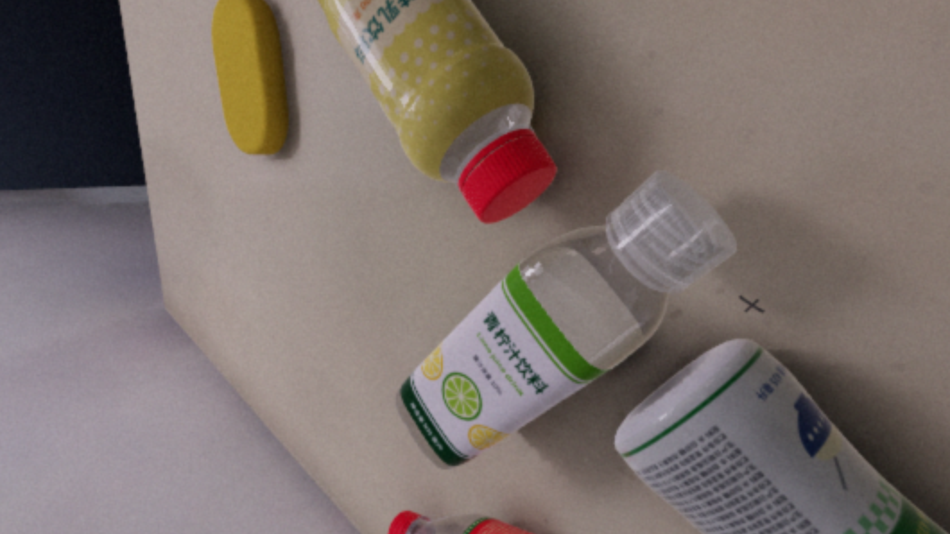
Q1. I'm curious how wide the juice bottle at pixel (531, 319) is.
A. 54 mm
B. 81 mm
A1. A. 54 mm

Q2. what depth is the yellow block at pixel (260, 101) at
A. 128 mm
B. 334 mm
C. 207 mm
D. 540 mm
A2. B. 334 mm

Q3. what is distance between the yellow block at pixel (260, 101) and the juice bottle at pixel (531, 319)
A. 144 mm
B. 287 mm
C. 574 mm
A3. B. 287 mm

